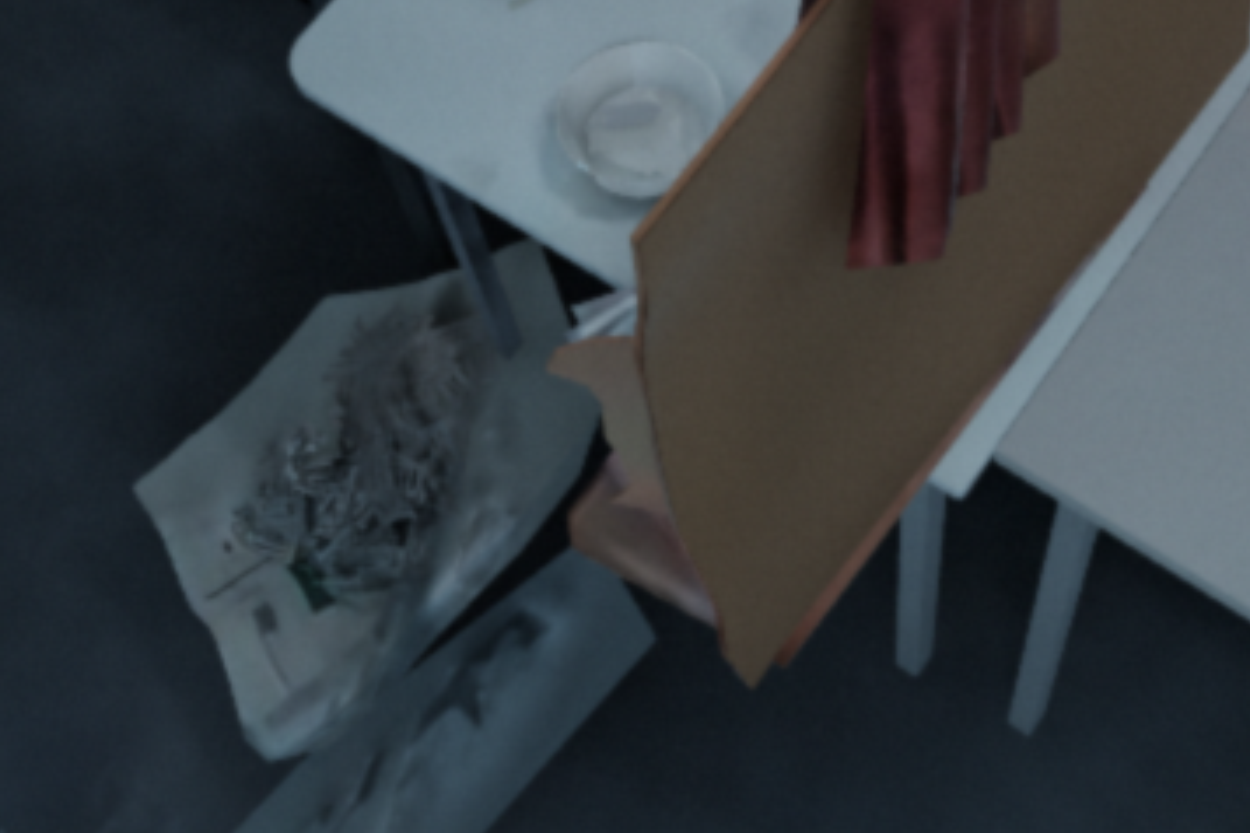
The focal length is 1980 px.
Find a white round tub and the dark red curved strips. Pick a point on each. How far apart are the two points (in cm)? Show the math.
White round tub: at (617, 75), depth ~ 147.2 cm
Dark red curved strips: at (954, 22), depth ~ 81.0 cm
Offset in the image plane ~ 12.3 cm
Depth offset = 147.2 - 81.0 = 66.2 cm
Total distance = sqrt(offset in the image plane**2 + depth offset**2) = sqrt(12.3**2 + 66.2**2) = 67.3 cm
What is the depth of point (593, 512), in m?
1.329
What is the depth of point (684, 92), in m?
1.470
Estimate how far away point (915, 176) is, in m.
0.897
